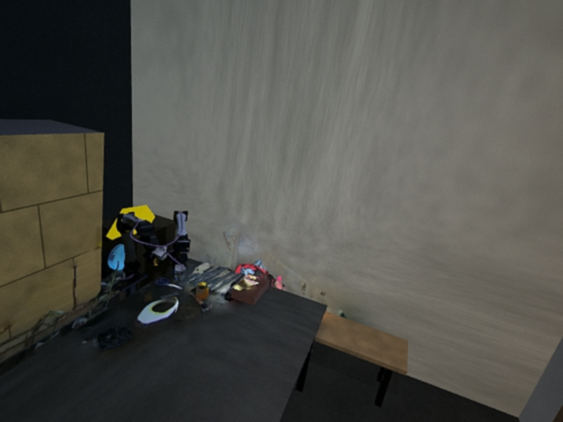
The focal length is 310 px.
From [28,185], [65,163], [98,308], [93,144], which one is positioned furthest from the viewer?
[98,308]

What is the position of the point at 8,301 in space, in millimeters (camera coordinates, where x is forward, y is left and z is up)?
(1661, 1477, -488)

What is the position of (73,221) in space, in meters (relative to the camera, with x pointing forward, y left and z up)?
(1.903, 1.289, -0.063)

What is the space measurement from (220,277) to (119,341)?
787 millimetres

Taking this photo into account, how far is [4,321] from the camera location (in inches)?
65.74

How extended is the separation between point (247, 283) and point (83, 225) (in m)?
1.13

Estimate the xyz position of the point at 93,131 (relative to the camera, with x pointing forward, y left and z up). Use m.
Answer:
(1.940, 1.186, 0.503)

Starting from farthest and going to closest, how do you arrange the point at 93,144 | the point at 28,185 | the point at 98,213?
1. the point at 98,213
2. the point at 93,144
3. the point at 28,185

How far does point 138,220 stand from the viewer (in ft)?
5.79

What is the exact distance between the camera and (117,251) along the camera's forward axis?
7.631 ft

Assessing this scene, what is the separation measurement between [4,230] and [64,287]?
0.55m

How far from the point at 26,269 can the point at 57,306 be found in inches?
14.31

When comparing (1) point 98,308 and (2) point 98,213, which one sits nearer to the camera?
(2) point 98,213

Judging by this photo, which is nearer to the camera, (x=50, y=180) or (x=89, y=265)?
(x=50, y=180)

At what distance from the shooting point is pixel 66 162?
1.77 meters

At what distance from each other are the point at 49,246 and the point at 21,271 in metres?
0.18

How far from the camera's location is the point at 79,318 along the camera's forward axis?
2.20 m

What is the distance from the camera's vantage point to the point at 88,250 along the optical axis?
205.7 cm

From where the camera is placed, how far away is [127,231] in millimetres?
1912

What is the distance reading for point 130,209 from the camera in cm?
245.4

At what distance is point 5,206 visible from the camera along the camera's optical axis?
1.54m

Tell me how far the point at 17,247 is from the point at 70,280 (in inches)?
17.10

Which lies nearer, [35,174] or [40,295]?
[35,174]
